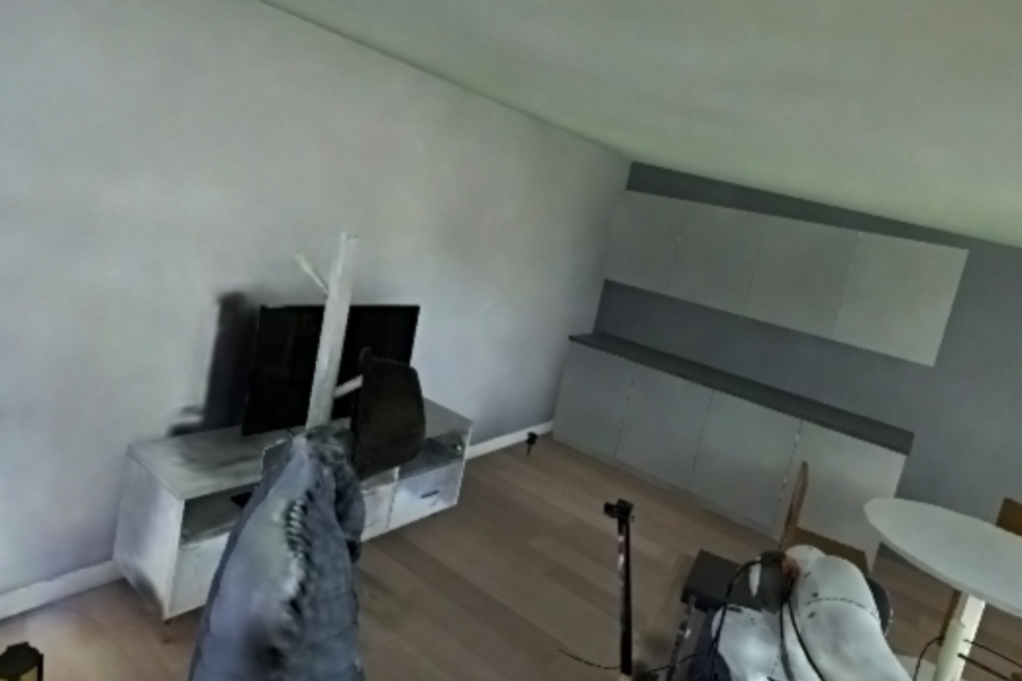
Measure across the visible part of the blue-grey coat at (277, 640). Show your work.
True size ≈ 26.2 cm
Edge pixels: (198, 631), (358, 651)
Size in pixels = √((358 − 198)² + (651 − 631)²) = 161 px
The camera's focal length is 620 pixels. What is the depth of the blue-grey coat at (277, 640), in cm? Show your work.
Depth = focal length × true size ÷ size in pixels = 620 × 26.2 ÷ 161 = 100.9 cm
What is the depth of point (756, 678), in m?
1.28
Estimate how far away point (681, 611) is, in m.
2.03
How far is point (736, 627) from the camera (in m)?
1.30
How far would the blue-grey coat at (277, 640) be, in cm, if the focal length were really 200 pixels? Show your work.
Depth = focal length × true size ÷ size in pixels = 200 × 26.2 ÷ 161 = 32.5 cm
